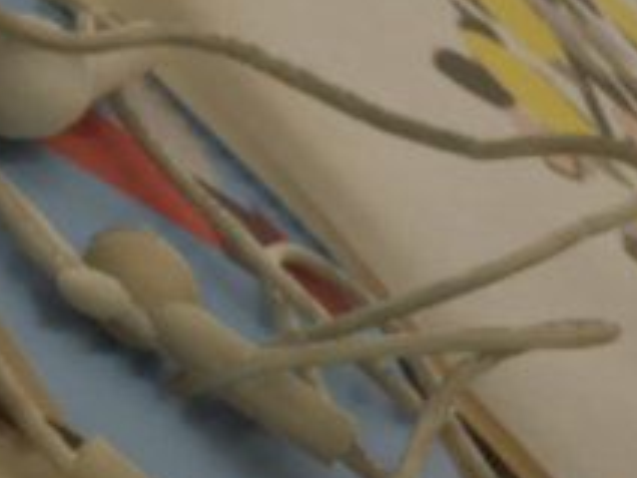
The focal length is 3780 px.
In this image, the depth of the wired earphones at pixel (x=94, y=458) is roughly 325 millimeters.
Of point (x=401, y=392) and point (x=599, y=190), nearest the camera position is point (x=401, y=392).
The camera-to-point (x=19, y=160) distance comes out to 380 millimeters.
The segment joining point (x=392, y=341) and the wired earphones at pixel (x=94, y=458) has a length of 41 millimeters.
